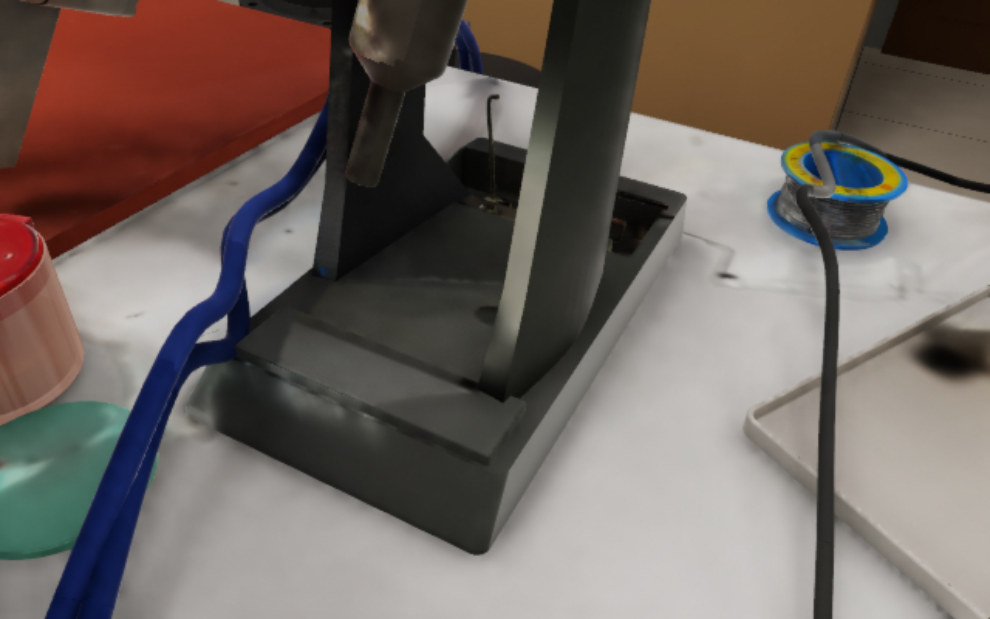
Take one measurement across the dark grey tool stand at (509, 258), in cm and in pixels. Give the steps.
True span ≈ 8.9 cm
Endpoints: (323, 190), (640, 306)
Apparent span = √((640 - 323)² + (306 - 190)²) = 338 px
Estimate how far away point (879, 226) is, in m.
0.27
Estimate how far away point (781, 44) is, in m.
1.82
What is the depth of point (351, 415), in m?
0.17
